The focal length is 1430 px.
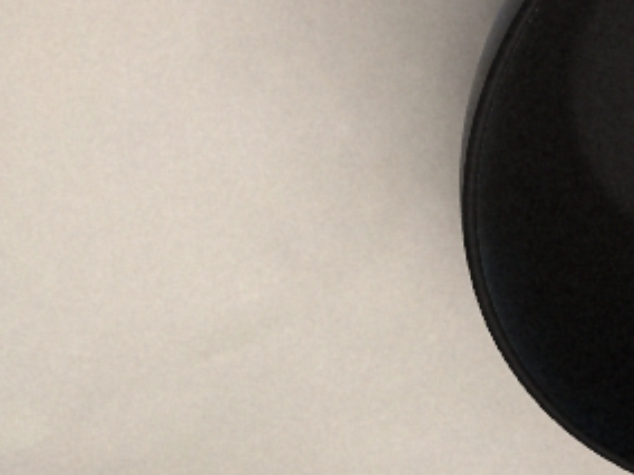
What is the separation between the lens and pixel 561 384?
1.081 ft

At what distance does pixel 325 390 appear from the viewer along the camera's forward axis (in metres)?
0.40

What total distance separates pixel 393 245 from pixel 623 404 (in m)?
0.07

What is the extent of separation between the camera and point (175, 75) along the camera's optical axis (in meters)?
0.36

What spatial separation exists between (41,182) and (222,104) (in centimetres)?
5.2

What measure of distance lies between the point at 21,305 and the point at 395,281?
101mm

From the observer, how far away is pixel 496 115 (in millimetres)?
330

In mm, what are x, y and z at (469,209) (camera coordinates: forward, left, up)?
(292, -31, 6)

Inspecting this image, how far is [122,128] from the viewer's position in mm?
362

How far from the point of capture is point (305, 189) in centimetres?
37.1

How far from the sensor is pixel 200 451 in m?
0.41

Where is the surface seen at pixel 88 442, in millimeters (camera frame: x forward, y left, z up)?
(402, 65, -58)

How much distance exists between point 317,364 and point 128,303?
0.178 feet

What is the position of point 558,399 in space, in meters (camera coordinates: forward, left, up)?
(0.321, -0.053, -0.036)

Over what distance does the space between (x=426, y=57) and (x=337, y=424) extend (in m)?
0.11

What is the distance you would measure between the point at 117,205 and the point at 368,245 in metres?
0.07

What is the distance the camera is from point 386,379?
15.61 inches

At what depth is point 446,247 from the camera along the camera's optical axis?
14.94 inches
